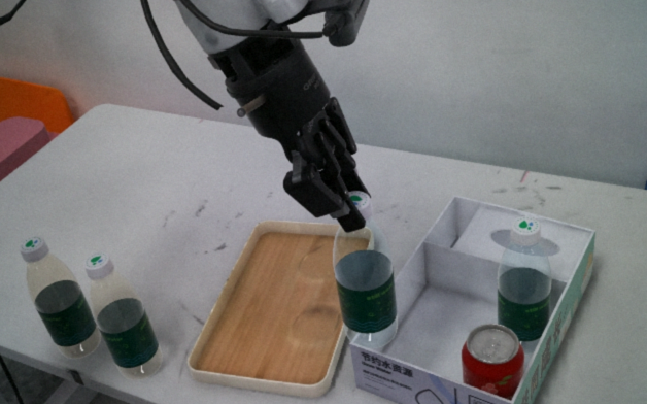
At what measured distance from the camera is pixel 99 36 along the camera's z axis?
1.698 m

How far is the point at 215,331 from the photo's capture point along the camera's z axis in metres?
1.026

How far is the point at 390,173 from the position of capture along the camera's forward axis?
126.0cm

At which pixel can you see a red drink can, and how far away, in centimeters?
(485, 367), 78.5 centimeters

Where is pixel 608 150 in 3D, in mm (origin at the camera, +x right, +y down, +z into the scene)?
(487, -87, 1295)

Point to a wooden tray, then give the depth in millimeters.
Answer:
(283, 275), 1094 millimeters

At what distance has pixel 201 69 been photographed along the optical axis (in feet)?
5.302

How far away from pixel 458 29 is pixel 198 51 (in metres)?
0.579

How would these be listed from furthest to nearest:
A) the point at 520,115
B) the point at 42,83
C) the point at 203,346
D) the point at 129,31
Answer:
the point at 42,83 > the point at 129,31 > the point at 520,115 > the point at 203,346

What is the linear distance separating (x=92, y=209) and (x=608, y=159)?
89.2cm

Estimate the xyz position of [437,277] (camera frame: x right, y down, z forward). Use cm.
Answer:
(15.4, 10.2, 102.3)

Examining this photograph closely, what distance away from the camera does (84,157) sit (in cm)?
143.8

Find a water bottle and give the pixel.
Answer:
(43, 279)

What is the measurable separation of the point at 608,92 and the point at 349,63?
466 millimetres

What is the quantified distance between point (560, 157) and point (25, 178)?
97.9 cm

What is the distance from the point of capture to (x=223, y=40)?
60.3 cm

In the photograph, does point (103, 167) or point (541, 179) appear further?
point (103, 167)

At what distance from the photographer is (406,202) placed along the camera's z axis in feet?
3.919

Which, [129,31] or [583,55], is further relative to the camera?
[129,31]

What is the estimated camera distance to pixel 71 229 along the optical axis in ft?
4.144
